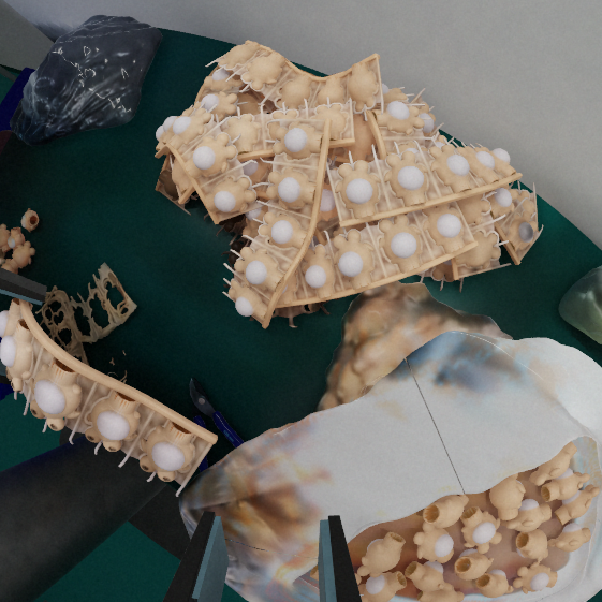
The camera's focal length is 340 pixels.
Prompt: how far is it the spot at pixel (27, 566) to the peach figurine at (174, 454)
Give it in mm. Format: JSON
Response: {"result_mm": 274}

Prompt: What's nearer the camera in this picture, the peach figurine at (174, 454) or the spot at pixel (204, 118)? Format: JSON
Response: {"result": "peach figurine at (174, 454)"}

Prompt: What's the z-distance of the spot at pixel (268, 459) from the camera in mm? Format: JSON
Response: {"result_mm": 224}

